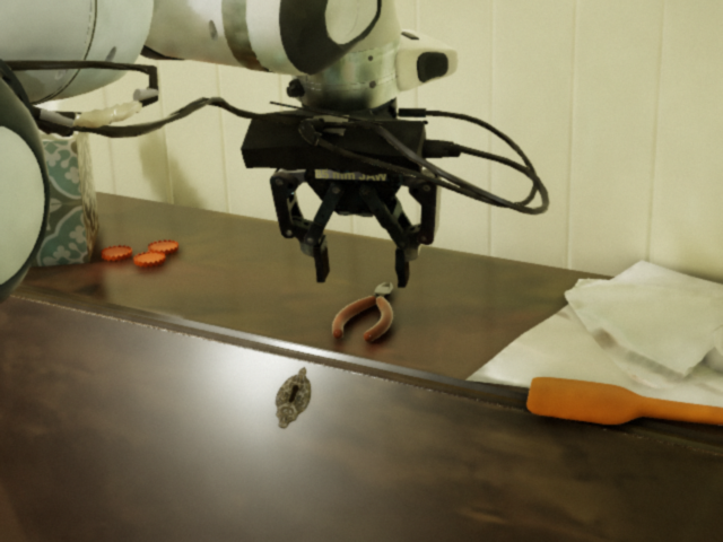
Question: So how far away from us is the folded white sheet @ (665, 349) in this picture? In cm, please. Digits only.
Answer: 99.3

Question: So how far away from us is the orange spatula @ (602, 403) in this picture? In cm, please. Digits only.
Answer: 91.8

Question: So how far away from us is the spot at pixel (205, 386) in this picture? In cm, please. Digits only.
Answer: 106.1

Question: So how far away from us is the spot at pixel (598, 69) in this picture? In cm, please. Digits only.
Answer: 114.9

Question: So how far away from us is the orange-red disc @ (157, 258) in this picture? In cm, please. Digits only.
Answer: 125.4

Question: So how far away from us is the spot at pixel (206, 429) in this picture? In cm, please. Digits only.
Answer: 104.2

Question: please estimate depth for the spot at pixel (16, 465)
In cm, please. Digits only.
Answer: 110.0

